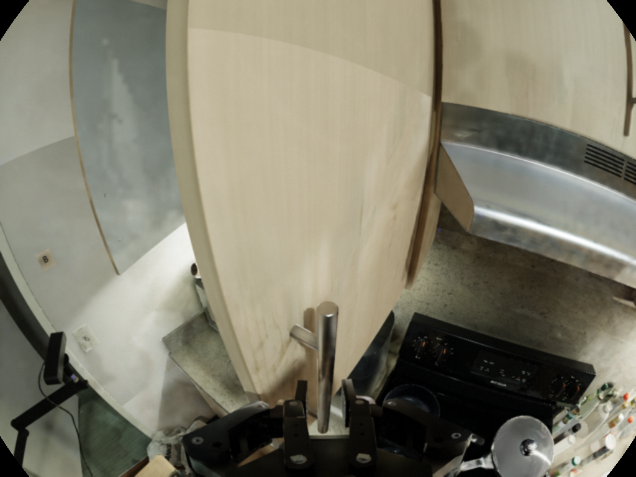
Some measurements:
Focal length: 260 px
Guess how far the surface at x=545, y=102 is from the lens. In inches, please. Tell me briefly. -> Roughly 9.1 in from the viewpoint.
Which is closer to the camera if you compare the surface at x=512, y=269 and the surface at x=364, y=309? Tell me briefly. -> Going with the surface at x=364, y=309.
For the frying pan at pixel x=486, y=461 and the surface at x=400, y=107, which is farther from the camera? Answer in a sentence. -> I'd go with the frying pan at pixel x=486, y=461.
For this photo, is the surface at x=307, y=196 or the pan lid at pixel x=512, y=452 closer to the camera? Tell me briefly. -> Closer: the surface at x=307, y=196
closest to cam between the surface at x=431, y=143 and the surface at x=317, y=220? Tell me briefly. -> Should be the surface at x=317, y=220.
